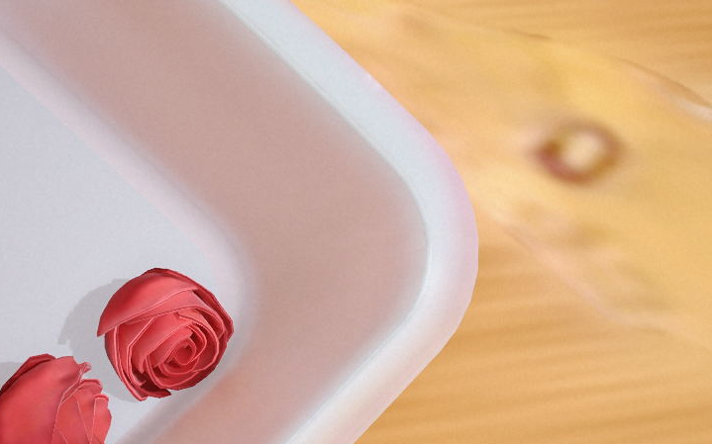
Pick the farther one: the spot at (322, 362) or the spot at (34, 290). The spot at (34, 290).
Pick the farther one: the spot at (258, 381) or the spot at (27, 88). The spot at (27, 88).
How far does the red rose @ (183, 343) lie from the point of view of this shot? No need to be exact. 35cm.
how far away is the spot at (334, 153) from the camera in this shot
No need to be exact. 34cm.
Is the spot at (21, 413) farther from the camera than the spot at (65, 243), or is it the other way around? The spot at (65, 243).
